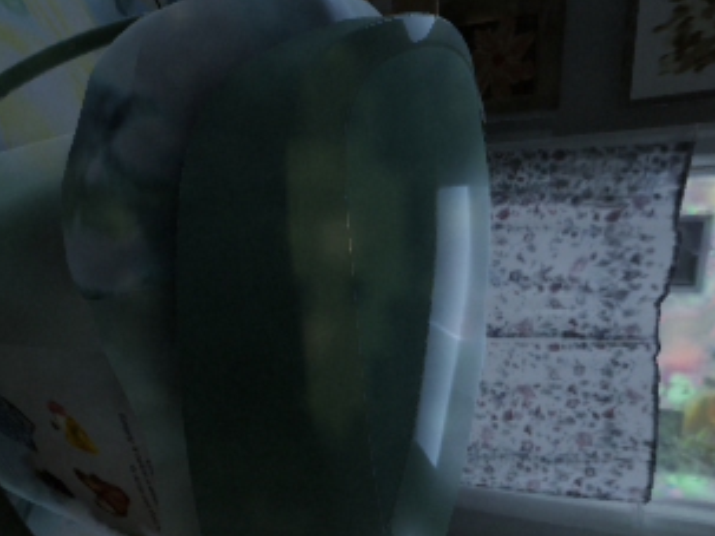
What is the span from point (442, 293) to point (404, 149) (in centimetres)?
4.5

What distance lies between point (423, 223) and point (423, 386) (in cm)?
4.5

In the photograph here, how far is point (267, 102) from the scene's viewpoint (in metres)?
0.076

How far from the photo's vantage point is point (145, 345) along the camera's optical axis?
0.268 feet

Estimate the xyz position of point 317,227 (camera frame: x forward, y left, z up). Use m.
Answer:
(0.080, 0.009, 0.007)

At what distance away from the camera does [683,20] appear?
4.325ft

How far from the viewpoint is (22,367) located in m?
0.119

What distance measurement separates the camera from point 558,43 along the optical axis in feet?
4.435

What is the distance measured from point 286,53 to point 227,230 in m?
0.037

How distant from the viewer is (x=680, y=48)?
4.374 feet

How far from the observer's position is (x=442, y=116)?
129 mm

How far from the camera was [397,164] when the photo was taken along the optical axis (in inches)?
4.10

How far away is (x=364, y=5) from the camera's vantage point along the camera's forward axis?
14.0cm

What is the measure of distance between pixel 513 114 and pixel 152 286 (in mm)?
1471

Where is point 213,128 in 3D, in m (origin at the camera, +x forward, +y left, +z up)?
(0.075, 0.026, 0.024)

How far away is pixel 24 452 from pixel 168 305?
118 mm

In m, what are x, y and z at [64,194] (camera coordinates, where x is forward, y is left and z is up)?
(0.073, 0.053, 0.013)
